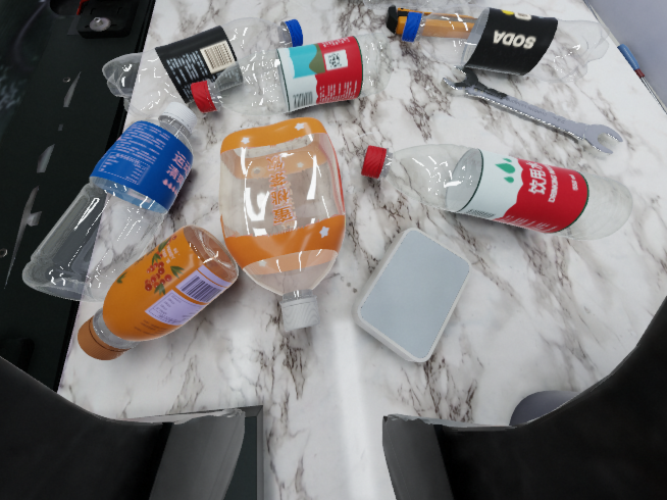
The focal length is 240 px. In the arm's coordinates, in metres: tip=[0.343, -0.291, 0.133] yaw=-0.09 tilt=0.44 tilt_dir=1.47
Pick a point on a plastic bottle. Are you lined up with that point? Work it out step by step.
Plastic bottle: at (458, 186)
Where the gripper would land: (313, 353)
Offset right in the picture ≈ 0.129 m
Offset up in the picture ≈ 0.140 m
Picture right, in the arm's axes = (cos(yaw), sin(yaw)) = (cos(-0.09), sin(-0.09)) = (0.996, -0.090)
Picture up, in the arm's axes = (-sin(yaw), cos(yaw)) = (0.090, 0.996)
Move = offset right × picture right + offset up × picture up = 0.129 × (0.996, -0.090) + 0.140 × (0.090, 0.996) = (0.141, 0.128) m
New position = tip + move = (0.343, -0.291) + (0.141, 0.128) = (0.484, -0.163) m
Length of the move = √(0.141² + 0.128²) = 0.190 m
Lined up (within 0.02 m)? 0.190 ≥ 0.02, so no
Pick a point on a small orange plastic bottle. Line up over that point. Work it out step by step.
Small orange plastic bottle: at (151, 294)
Where the gripper would land: (313, 353)
Offset right in the picture ≈ -0.116 m
Offset up in the picture ≈ 0.047 m
Picture right, in the arm's axes = (cos(yaw), sin(yaw)) = (cos(-0.09), sin(-0.09)) = (0.996, -0.090)
Picture up, in the arm's axes = (-sin(yaw), cos(yaw)) = (0.090, 0.996)
Move = offset right × picture right + offset up × picture up = -0.116 × (0.996, -0.090) + 0.047 × (0.090, 0.996) = (-0.111, 0.057) m
New position = tip + move = (0.343, -0.291) + (-0.111, 0.057) = (0.232, -0.234) m
Length of the move = √((-0.111)² + 0.057²) = 0.125 m
Already lined up (within 0.02 m)? 0.125 ≥ 0.02, so no
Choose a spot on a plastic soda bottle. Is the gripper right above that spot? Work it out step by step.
Plastic soda bottle: at (549, 62)
Where the gripper would land: (313, 353)
Offset right in the picture ≈ 0.290 m
Offset up in the picture ≈ 0.324 m
Picture right, in the arm's axes = (cos(yaw), sin(yaw)) = (cos(-0.09), sin(-0.09)) = (0.996, -0.090)
Picture up, in the arm's axes = (-sin(yaw), cos(yaw)) = (0.090, 0.996)
Move = offset right × picture right + offset up × picture up = 0.290 × (0.996, -0.090) + 0.324 × (0.090, 0.996) = (0.318, 0.297) m
New position = tip + move = (0.343, -0.291) + (0.318, 0.297) = (0.661, 0.006) m
Length of the move = √(0.318² + 0.297²) = 0.435 m
Lined up (within 0.02 m)? 0.435 ≥ 0.02, so no
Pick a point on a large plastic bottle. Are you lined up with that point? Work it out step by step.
Large plastic bottle: at (284, 201)
Where the gripper would land: (313, 353)
Offset right in the picture ≈ -0.025 m
Offset up in the picture ≈ 0.124 m
Picture right, in the arm's axes = (cos(yaw), sin(yaw)) = (cos(-0.09), sin(-0.09)) = (0.996, -0.090)
Picture up, in the arm's axes = (-sin(yaw), cos(yaw)) = (0.090, 0.996)
Move = offset right × picture right + offset up × picture up = -0.025 × (0.996, -0.090) + 0.124 × (0.090, 0.996) = (-0.014, 0.126) m
New position = tip + move = (0.343, -0.291) + (-0.014, 0.126) = (0.329, -0.165) m
Length of the move = √((-0.014)² + 0.126²) = 0.127 m
Lined up (within 0.02 m)? 0.127 ≥ 0.02, so no
